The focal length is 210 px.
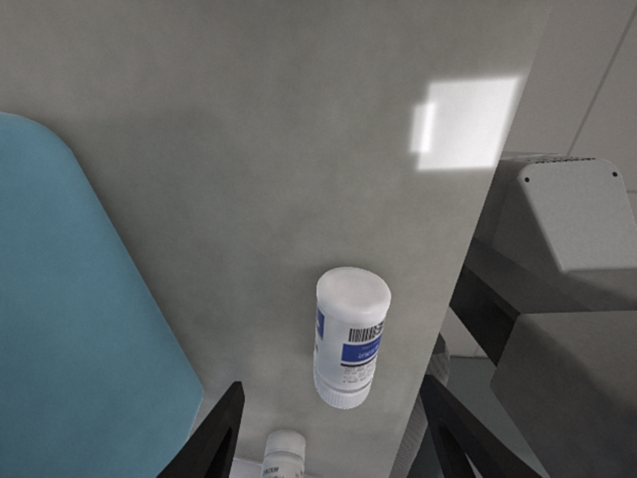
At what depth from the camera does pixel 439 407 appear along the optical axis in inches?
3.33

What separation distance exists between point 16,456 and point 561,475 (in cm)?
47.1

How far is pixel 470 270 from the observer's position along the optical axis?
430 millimetres

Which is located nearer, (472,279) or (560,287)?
(472,279)

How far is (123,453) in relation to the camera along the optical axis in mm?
124

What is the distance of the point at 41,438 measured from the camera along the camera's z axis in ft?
0.299

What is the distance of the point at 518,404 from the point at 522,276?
0.711ft

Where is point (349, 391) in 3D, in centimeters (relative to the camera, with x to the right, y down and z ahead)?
(2.0, 9.9, 13.8)

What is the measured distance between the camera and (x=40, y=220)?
0.333 ft

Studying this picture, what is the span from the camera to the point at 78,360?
108 mm

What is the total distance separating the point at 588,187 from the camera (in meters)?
0.457

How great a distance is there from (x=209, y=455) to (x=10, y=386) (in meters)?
0.089

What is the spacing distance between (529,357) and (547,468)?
5.07 inches

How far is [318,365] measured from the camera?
0.145m

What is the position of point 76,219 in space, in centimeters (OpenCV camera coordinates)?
(-13.3, -1.1, 11.7)

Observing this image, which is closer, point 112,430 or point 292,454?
point 112,430
